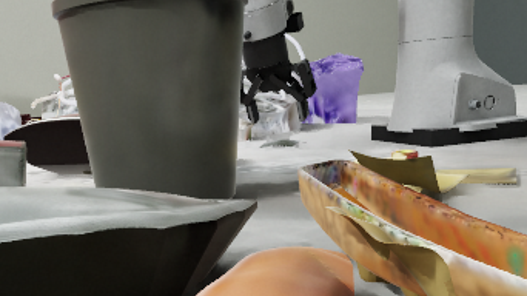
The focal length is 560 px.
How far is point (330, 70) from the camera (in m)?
1.340
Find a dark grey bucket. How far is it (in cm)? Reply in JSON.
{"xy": [173, 107], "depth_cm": 52.0}
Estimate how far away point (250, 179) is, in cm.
71.3
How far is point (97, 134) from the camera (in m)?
0.552
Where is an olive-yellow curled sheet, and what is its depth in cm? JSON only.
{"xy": [424, 259], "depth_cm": 24.8}
